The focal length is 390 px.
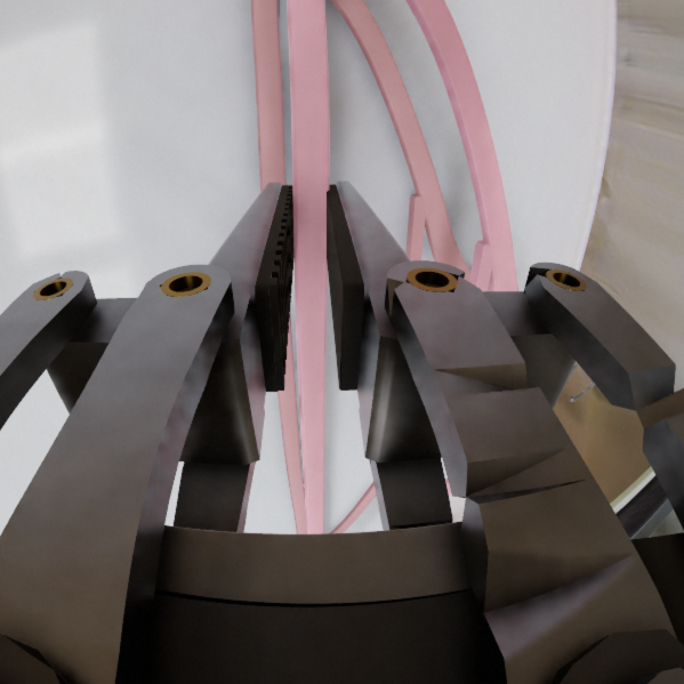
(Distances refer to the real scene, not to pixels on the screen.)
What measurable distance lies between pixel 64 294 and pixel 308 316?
8.2 centimetres

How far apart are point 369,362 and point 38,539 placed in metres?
0.042

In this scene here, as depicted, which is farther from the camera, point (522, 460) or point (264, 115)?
point (264, 115)

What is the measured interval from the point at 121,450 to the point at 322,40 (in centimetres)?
9.4

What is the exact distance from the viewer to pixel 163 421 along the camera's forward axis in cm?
2.5

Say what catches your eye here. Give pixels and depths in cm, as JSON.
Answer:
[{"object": "pink hanger", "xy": [417, 151], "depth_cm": 14.4}]

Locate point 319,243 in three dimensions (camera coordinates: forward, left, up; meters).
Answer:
(0.104, 0.006, 0.027)

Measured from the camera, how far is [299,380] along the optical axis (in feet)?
0.432

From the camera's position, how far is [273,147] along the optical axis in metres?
0.124

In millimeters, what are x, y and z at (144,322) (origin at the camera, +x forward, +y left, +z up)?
(34, 19, 2)

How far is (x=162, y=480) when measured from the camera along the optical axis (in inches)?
0.90

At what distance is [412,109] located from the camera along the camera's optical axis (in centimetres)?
13.3

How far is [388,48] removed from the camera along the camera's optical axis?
11.5 cm

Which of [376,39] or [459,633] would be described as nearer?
[459,633]

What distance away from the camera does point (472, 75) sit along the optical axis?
0.089 metres

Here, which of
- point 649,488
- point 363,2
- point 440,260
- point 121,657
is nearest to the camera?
point 121,657

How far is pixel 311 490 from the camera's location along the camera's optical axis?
173 mm
